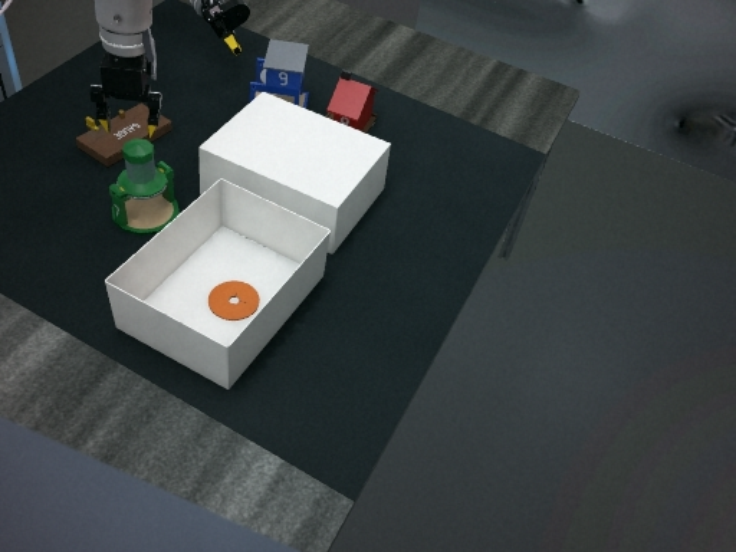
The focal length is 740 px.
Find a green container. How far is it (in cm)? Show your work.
Location: (137, 176)
Endpoints: (142, 139), (142, 196)
Apparent span = 196 − 139 = 57 px
Actual span ≈ 12.7 cm
Depth = focal length × actual span ÷ apparent span = 740 × 12.7 ÷ 57 = 164.9 cm
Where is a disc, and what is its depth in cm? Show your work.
Location: (217, 305)
Endpoints: (208, 300), (260, 300)
Apparent span = 260 − 208 = 52 px
Actual span ≈ 10.9 cm
Depth = focal length × actual span ÷ apparent span = 740 × 10.9 ÷ 52 = 155.1 cm
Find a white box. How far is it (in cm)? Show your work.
Location: (260, 253)
Endpoints: (155, 349), (276, 204)
Apparent span = √((276 − 155)² + (349 − 204)²) = 189 px
Actual span ≈ 40.8 cm
Depth = focal length × actual span ÷ apparent span = 740 × 40.8 ÷ 189 = 159.7 cm
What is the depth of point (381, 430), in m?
1.443
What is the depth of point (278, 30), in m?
2.390
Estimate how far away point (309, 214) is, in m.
1.696
